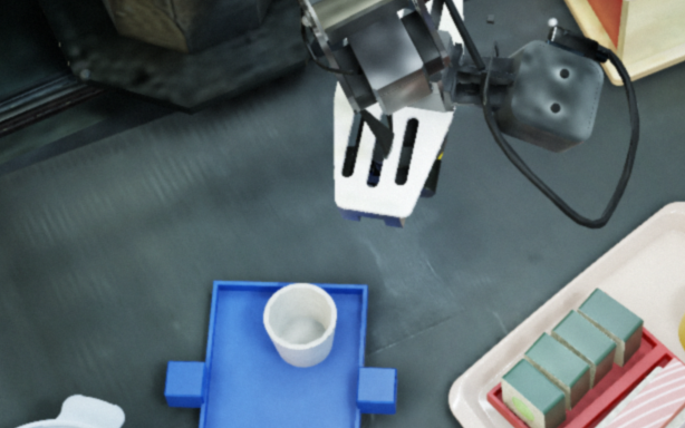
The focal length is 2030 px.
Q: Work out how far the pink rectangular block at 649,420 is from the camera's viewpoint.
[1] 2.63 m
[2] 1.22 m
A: 2
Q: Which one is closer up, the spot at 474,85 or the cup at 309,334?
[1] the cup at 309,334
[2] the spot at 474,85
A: 2
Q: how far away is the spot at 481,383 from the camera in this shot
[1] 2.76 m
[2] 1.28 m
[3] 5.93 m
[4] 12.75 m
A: 2
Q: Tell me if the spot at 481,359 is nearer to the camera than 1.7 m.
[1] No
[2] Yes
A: 2
